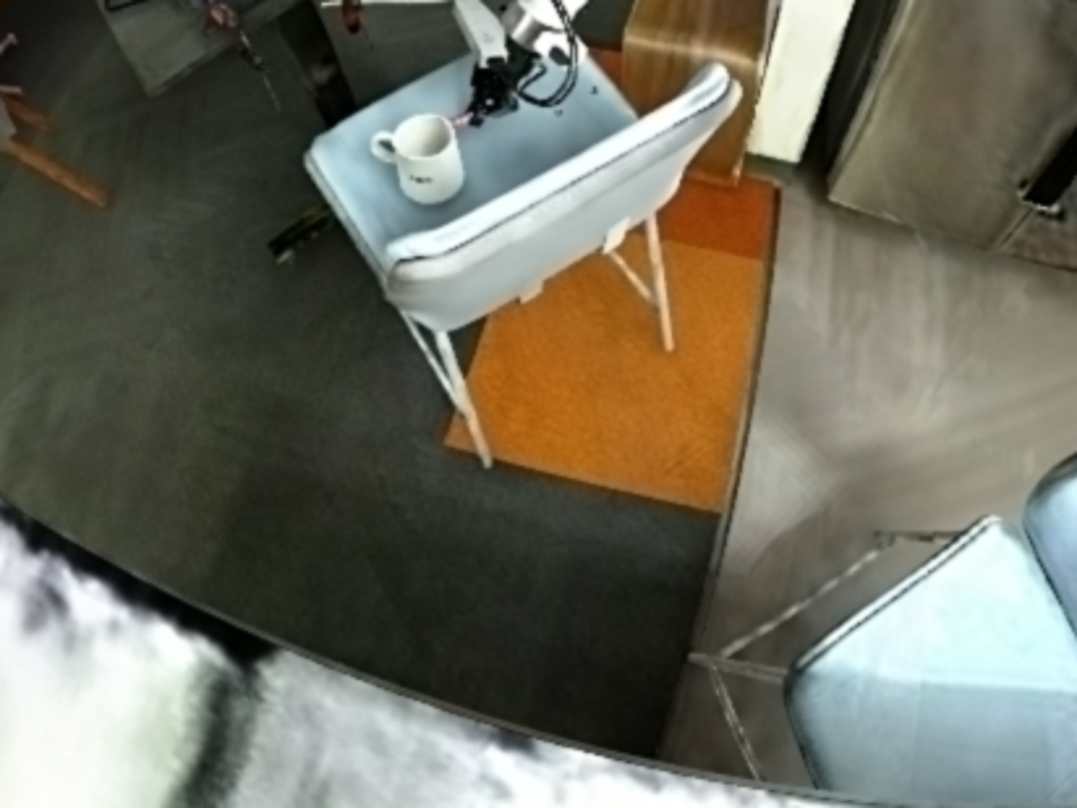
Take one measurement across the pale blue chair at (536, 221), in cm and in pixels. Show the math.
True size ≈ 46.0 cm
Edge pixels: (394, 306), (739, 101)
Size in the image = √((739 − 394)² + (306 − 101)²) = 401 px
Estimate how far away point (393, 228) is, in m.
1.033
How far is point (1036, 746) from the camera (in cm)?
58.2
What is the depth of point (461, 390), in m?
1.220
